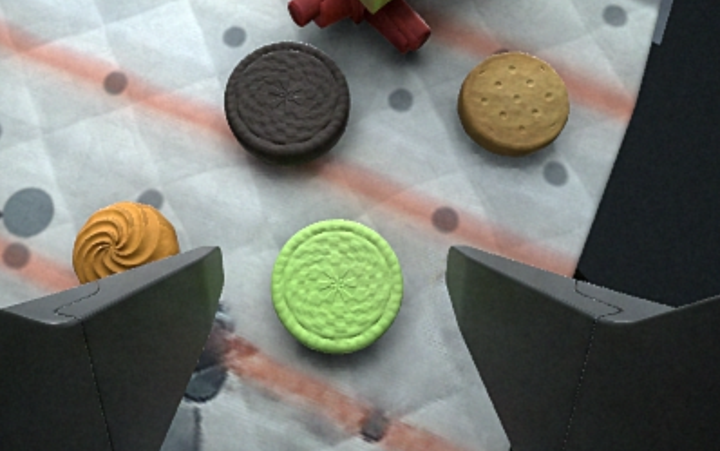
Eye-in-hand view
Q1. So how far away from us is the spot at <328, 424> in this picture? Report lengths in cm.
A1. 12.6 cm.

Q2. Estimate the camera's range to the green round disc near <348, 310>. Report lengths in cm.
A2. 12.4 cm.

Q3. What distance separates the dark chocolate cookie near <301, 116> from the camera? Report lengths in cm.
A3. 13.6 cm.

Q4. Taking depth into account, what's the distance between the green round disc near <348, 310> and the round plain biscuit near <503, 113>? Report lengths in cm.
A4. 8.5 cm.

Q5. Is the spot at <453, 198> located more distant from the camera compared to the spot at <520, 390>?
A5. Yep.

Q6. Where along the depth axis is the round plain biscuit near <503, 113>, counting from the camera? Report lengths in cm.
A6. 14.5 cm.

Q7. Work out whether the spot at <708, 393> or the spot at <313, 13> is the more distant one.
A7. The spot at <313, 13>.

